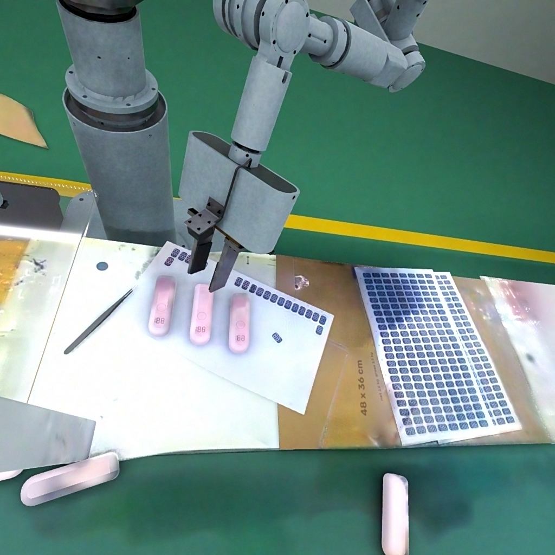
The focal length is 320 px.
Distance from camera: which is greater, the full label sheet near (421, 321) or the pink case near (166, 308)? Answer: full label sheet
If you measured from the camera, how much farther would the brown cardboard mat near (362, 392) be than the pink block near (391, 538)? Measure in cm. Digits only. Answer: 9.7
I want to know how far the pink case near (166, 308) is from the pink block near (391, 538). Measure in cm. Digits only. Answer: 43.7
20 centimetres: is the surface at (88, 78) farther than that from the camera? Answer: yes
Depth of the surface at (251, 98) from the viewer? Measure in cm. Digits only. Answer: 31.7
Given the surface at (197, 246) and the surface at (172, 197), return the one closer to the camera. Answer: surface at (197, 246)
